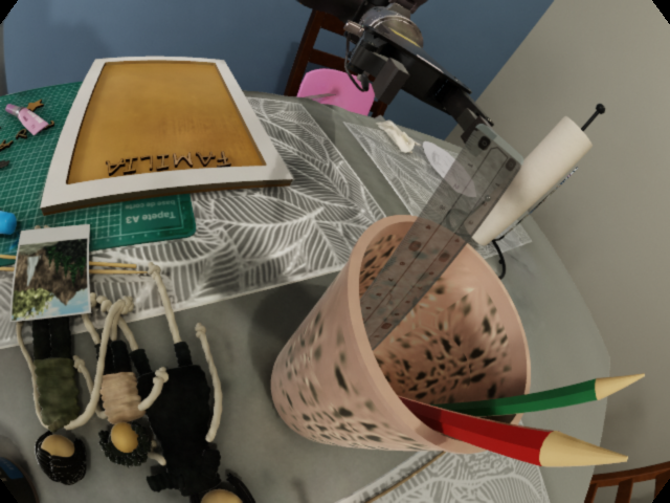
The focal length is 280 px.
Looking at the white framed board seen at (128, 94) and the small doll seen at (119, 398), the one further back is the white framed board.
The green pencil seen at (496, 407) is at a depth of 3.1 inches.
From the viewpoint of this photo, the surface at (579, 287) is 41.6 inches away.
